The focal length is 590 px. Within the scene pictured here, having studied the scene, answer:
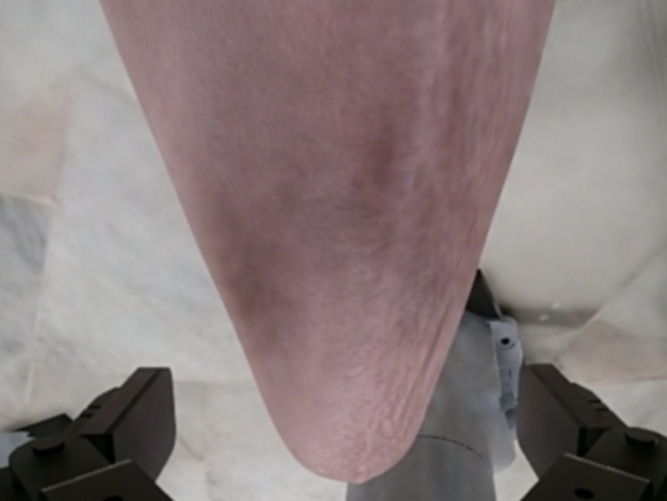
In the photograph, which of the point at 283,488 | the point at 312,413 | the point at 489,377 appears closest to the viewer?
the point at 312,413

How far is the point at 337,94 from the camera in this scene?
4.96 inches

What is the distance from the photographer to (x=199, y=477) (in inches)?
28.78

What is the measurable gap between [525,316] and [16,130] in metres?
0.456

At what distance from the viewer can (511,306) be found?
525mm

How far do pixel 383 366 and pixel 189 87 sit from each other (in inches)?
3.27

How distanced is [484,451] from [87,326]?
40.6 cm

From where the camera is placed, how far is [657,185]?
44.4 cm

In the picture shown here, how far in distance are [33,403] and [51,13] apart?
448mm

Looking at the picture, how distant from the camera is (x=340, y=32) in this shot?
12.0 cm

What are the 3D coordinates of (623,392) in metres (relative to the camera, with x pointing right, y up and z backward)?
(0.292, -0.143, -0.569)

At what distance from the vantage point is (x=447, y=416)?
42.0 centimetres

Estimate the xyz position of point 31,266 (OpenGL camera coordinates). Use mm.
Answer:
(-280, -17, -562)

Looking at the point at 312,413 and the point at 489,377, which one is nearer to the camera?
the point at 312,413

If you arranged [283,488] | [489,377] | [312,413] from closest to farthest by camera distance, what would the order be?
1. [312,413]
2. [489,377]
3. [283,488]

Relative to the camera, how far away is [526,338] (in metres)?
0.544

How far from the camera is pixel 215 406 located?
649 mm

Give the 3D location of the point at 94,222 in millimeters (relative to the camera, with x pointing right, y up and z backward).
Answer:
(-207, 23, -525)

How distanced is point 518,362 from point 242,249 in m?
0.441

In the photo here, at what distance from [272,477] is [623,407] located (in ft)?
1.357

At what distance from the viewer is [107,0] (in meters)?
0.166

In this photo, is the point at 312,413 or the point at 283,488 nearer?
the point at 312,413
